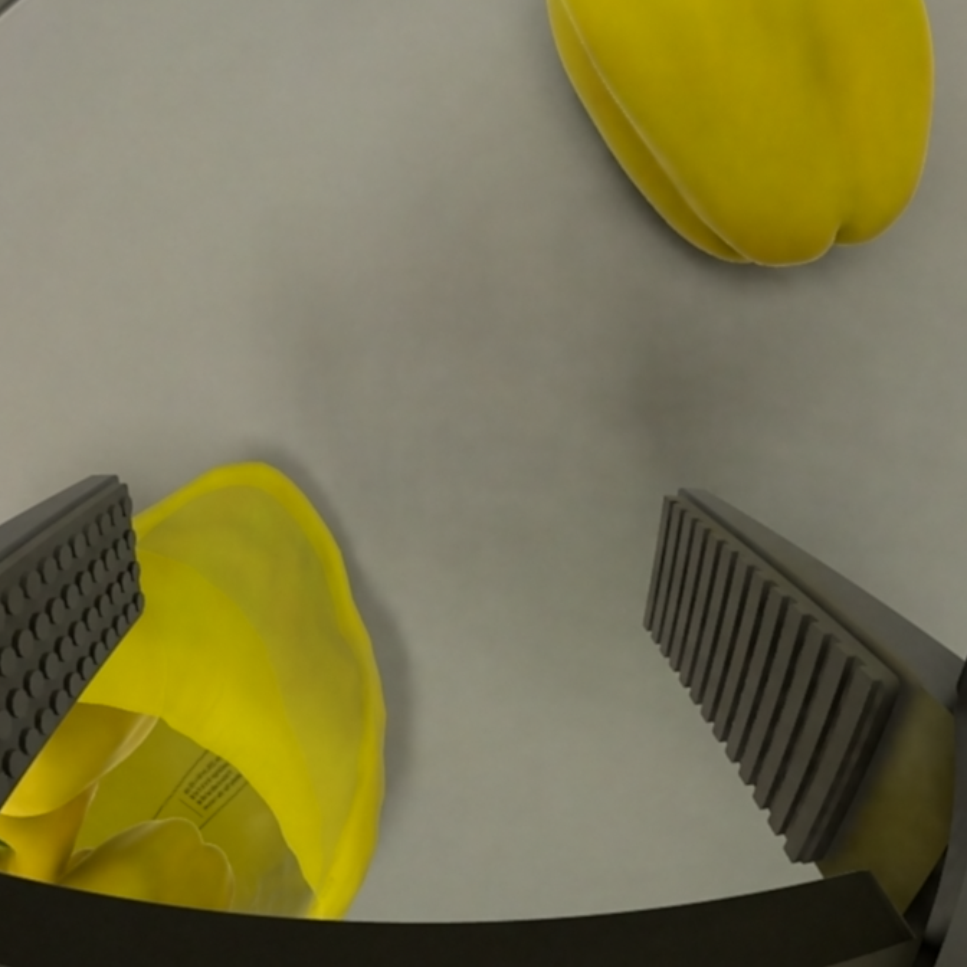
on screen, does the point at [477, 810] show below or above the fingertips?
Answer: In the image, the point at [477, 810] is below the fingertips.
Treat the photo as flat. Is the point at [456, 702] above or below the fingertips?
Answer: In the photo, the point at [456, 702] is below the fingertips.
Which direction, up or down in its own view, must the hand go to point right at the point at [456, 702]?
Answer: The gripper should go down.
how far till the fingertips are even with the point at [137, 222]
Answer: About 9.3 cm.
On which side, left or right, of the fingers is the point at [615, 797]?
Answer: Right, no doubt.
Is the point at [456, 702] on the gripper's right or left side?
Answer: Going by the photo, right.
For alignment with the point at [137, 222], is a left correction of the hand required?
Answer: Yes.
